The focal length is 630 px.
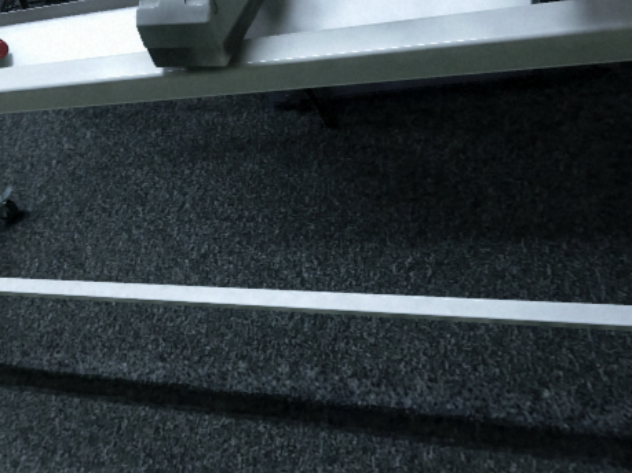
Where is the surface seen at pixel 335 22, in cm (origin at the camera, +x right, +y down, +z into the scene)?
(1.2, -14.3, 42.5)

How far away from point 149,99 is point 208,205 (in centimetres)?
76.6

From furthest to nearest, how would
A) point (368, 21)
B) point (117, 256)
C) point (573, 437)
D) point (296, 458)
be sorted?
point (117, 256) > point (296, 458) > point (573, 437) > point (368, 21)

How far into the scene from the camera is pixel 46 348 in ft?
3.763

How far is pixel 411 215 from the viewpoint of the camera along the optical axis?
1087 mm

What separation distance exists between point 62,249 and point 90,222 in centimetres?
7.9

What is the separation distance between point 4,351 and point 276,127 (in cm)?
68.4

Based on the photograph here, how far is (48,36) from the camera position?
0.498m

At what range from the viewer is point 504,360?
3.135ft

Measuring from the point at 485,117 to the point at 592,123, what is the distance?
162 millimetres

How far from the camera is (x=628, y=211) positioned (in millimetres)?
1007

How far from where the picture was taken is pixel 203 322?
1.093 meters

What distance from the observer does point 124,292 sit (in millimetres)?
905

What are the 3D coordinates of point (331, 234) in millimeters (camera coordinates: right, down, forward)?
(23, -4, 1107)

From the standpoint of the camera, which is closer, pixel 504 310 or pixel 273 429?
pixel 504 310

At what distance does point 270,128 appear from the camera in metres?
1.238

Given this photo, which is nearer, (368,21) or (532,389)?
(368,21)
